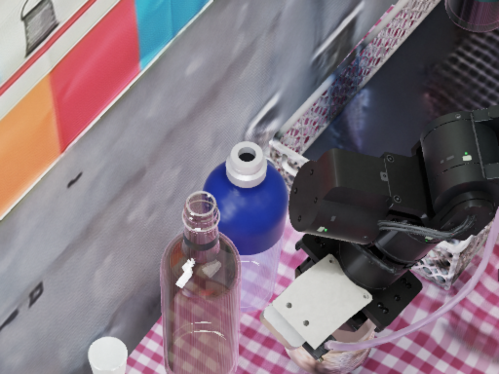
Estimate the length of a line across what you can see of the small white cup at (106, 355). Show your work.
Physical size: about 3.9 cm
Endpoints: (87, 355), (127, 355)
Size in the image = 127 - 87 = 40 px
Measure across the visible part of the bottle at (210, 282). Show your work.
Physical size: about 7.3 cm
Endpoints: (161, 282), (241, 282)
Size in the image = 241 - 161 = 80 px
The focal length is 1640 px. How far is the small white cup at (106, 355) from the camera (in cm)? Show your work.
Depth = focal length * physical size / size in the image = 1640 * 3.9 / 40 = 159.9 cm
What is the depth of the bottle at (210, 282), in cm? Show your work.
Depth = focal length * physical size / size in the image = 1640 * 7.3 / 80 = 149.7 cm
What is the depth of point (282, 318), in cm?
132.4
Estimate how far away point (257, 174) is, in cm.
149.0
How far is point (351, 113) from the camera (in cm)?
175.0
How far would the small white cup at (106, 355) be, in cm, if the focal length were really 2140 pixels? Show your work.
Depth = focal length * physical size / size in the image = 2140 * 3.9 / 40 = 208.7 cm
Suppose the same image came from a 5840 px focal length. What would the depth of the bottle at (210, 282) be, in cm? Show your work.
Depth = focal length * physical size / size in the image = 5840 * 7.3 / 80 = 532.9 cm
